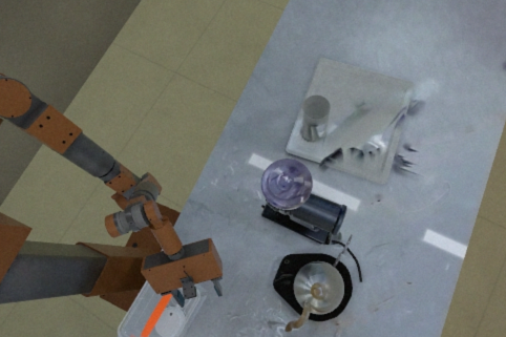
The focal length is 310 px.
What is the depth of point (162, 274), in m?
0.698
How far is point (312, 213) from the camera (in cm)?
82.3
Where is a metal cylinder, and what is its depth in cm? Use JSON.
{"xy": [312, 125], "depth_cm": 100.4}
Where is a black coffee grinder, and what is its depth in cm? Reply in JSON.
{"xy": [316, 220], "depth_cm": 82.6}
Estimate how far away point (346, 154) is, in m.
1.081
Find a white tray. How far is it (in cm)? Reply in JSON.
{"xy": [363, 125], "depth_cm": 110.3}
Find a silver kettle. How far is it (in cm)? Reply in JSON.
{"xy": [333, 270], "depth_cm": 89.6}
